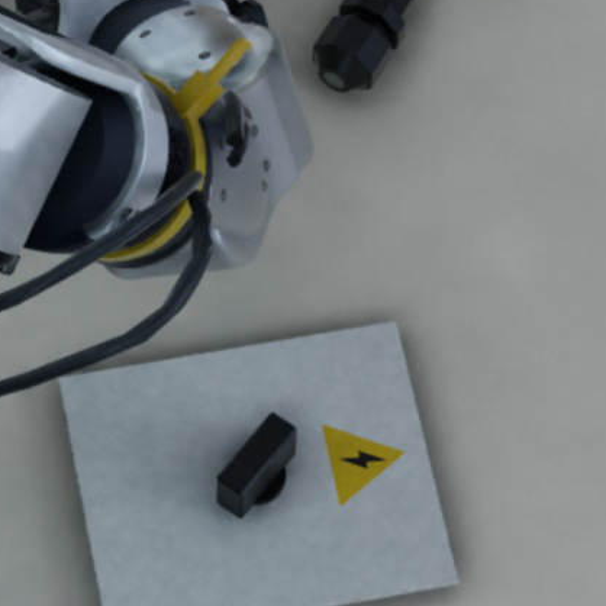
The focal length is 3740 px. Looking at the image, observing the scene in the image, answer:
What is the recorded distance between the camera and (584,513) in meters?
1.385

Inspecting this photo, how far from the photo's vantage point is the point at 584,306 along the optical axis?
142.5 cm

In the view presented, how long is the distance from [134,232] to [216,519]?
26.1cm

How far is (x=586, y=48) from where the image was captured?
1478 mm

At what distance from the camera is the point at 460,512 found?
138.4cm

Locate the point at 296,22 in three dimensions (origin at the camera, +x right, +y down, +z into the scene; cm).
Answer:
(-0.3, -11.1, 148.0)

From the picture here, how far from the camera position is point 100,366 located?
1.408 m

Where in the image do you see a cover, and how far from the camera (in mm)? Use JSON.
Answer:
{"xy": [308, 480], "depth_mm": 1373}

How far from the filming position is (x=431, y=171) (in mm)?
1450

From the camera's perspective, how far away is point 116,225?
1.160m

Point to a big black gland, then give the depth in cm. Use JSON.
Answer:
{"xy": [377, 25], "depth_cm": 145.5}

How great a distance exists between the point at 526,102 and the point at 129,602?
0.873 ft

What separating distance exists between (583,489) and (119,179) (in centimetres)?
30.8

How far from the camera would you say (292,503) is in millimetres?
1369

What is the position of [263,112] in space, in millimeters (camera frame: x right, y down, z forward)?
(-13, -64, 1267)
